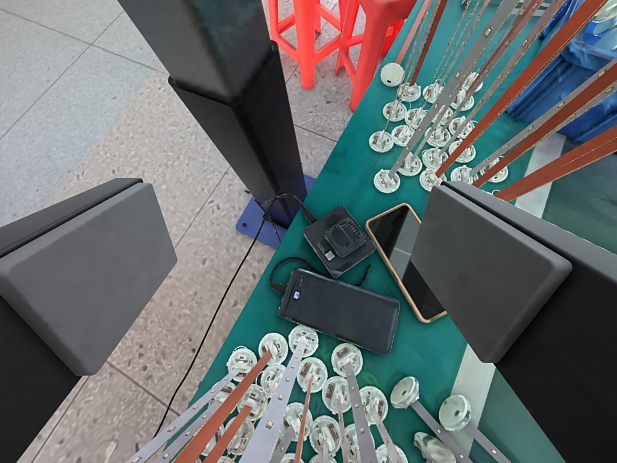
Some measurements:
Tell me whether the black power bank is left or right of the end effector. Answer in a sentence.
With the gripper as reference, the black power bank sits to the right.

To reach the surface at x=483, y=420, how far do I go left or right, up or down, forward or back? Measure in millimetres. Answer in a sentence.
My fingers reach the surface at x=483, y=420 once I move 224 mm right, 312 mm down and 51 mm forward.

Are my finger tips less than 600 mm off from the surface at x=270, y=261?
yes

Question for the scene: gripper goes 80 mm ahead in its facing direction — is the black power bank still beyond it?
yes

To get the tool pointing straight at the surface at x=223, y=393, which way do I go and by how much? Measure in millimetres. Answer in a sentence.
The planar move that aligns the end effector with the surface at x=223, y=393 is 107 mm left and 312 mm down.

Please estimate how far the surface at x=223, y=393 lies ahead of the gripper tips along its pointing axis. Measure in millimetres. Answer in a sentence.
The approach depth from the fingertips to the surface at x=223, y=393 is about 95 mm.

